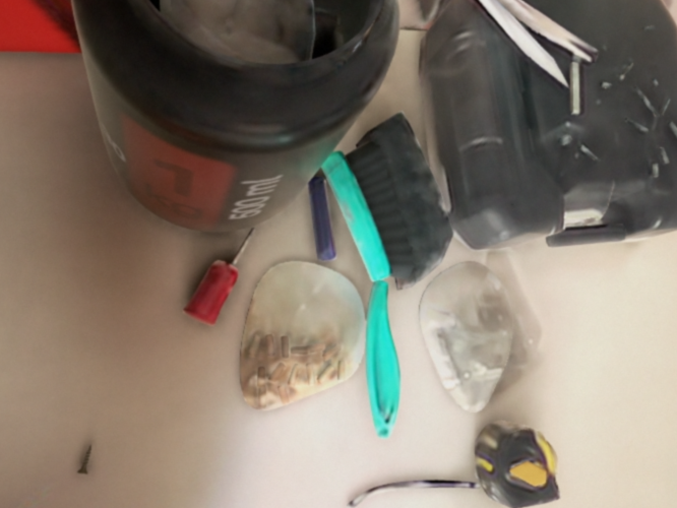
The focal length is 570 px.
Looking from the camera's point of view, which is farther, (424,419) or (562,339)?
(562,339)

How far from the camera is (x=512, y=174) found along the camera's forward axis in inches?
15.07

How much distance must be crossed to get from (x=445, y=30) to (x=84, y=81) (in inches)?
11.03

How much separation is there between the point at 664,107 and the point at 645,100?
0.060 ft

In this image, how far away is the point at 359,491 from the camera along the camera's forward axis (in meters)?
0.421

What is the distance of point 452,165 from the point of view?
44.9 cm

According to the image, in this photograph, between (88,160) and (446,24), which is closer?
(88,160)

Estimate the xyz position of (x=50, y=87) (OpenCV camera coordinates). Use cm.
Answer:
(-20.7, -11.9, 40.9)

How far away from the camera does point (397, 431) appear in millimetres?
438

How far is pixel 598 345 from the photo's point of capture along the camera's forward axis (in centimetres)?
50.4

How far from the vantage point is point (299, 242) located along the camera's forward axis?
0.442 meters

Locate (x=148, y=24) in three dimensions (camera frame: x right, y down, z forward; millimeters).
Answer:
(-75, -91, 227)

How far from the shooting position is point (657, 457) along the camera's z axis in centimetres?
50.1

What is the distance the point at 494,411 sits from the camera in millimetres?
464

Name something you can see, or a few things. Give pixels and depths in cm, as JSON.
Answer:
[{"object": "black yellow tape measure", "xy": [525, 454], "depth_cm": 42.3}, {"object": "turquoise black brush", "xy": [396, 224], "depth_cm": 42.3}, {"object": "pale pointed slivers", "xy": [498, 7], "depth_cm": 39.3}, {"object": "purple pen", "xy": [316, 193], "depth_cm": 43.8}, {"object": "stubby red screwdriver", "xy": [220, 283], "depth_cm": 39.8}]

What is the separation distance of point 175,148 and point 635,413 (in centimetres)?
45.8

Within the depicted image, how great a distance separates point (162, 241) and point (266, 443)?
0.541 feet

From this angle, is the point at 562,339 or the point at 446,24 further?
the point at 562,339
